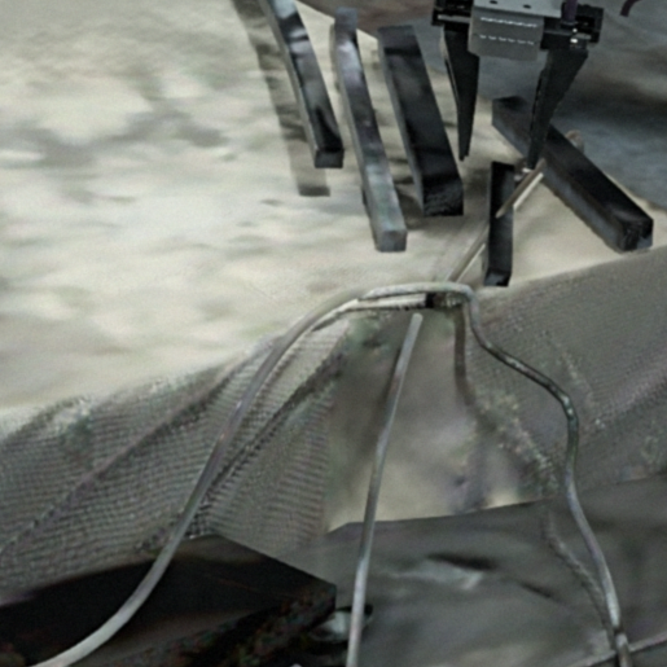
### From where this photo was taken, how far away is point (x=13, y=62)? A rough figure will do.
2.3 m.

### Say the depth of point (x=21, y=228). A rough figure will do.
2.1 m.

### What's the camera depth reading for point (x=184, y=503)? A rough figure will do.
1.9 m.

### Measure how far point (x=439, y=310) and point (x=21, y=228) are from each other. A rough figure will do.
0.3 m.

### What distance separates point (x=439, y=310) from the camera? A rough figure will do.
2.0 m.

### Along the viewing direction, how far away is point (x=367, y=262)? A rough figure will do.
2.0 m.

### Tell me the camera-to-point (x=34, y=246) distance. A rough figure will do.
2.0 m.

